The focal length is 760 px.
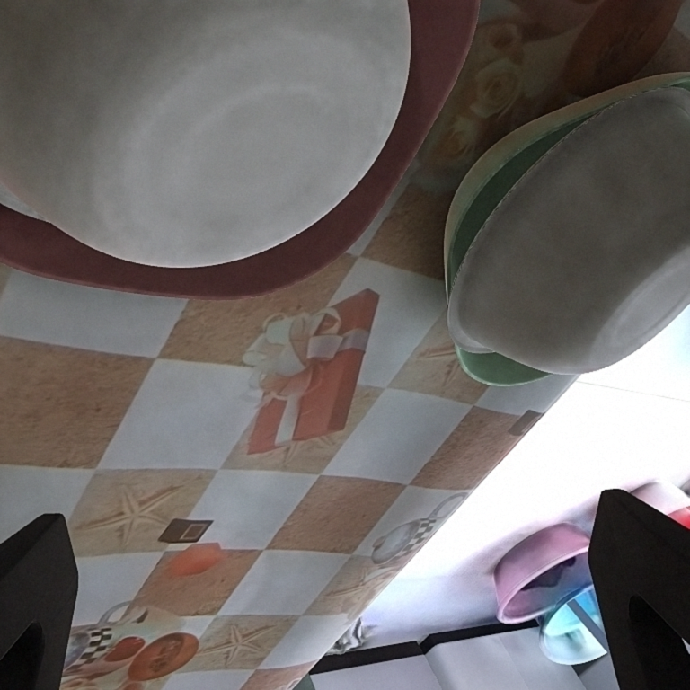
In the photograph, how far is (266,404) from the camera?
35.7cm

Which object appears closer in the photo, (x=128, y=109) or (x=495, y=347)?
(x=128, y=109)

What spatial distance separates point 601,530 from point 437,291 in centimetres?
24.6

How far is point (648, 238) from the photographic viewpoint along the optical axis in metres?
0.263

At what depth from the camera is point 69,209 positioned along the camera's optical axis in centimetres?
17.4

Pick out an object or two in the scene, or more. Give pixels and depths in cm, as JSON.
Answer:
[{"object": "white bowl", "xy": [597, 235], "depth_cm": 26.4}]

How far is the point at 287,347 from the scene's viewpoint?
0.336m

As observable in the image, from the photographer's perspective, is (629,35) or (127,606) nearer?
(629,35)

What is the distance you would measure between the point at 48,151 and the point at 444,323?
0.781 ft

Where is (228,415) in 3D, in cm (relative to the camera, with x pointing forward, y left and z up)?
(35.1, 5.4, -3.2)

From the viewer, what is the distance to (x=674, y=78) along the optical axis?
278 mm

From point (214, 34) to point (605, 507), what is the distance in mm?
111

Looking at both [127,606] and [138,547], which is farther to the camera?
[127,606]

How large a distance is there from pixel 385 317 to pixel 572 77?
4.97 inches

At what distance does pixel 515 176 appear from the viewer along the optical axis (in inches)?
12.35

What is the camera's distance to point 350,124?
0.614ft

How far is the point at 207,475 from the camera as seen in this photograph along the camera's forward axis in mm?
376

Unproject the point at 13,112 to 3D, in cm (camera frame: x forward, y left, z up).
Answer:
(15.8, 6.9, 4.8)
